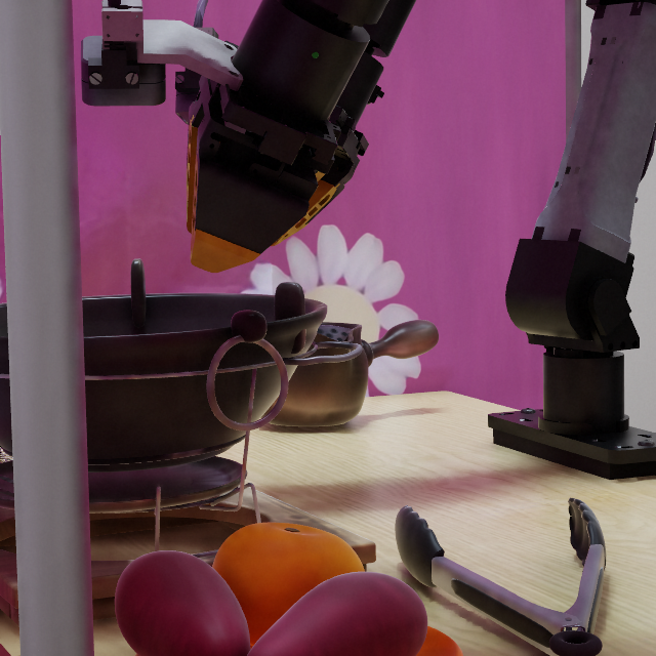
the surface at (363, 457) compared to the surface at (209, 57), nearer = surface at (209, 57)
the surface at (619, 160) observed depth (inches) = 53.6
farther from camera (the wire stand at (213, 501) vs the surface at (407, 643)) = wire stand at (213, 501)
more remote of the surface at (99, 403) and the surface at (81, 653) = surface at (99, 403)
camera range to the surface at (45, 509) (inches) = 20.4
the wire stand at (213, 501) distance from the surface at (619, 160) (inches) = 19.8
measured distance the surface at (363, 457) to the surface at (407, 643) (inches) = 24.5
